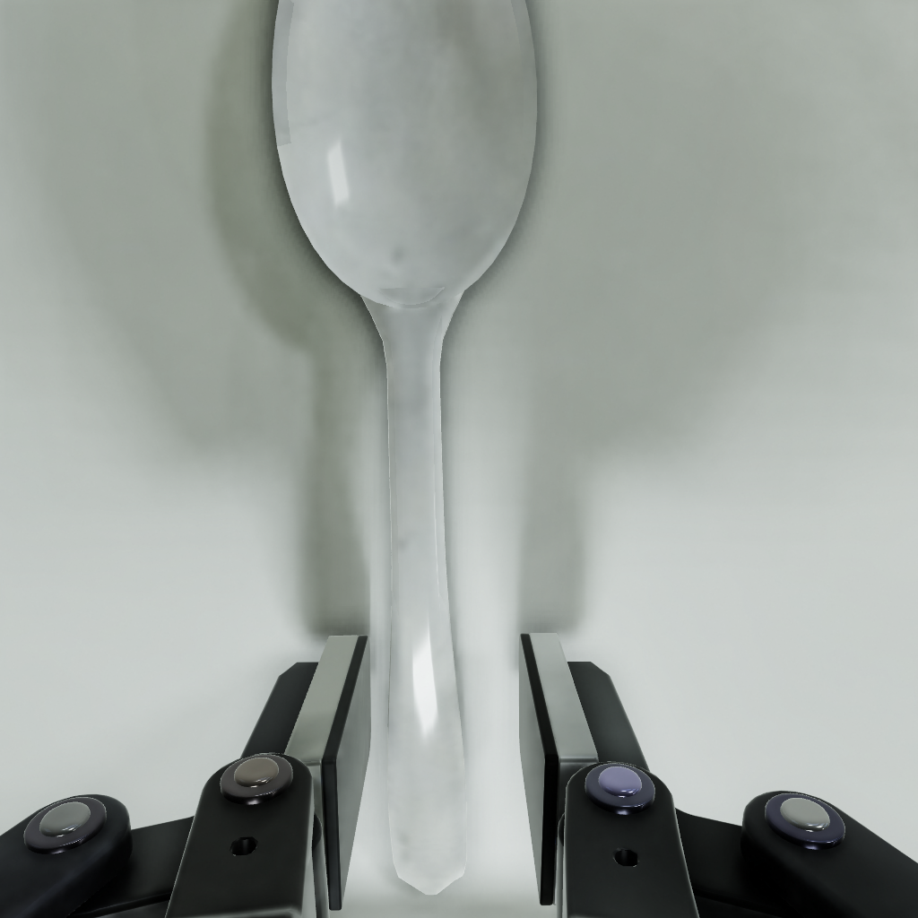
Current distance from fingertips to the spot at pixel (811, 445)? roughly 7.4 cm
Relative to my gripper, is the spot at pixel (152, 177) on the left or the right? The answer is left.
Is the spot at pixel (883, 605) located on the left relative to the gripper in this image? No.
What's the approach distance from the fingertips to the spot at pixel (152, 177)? Close to 0.7 cm.
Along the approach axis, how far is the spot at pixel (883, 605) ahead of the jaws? Close to 0.9 cm.
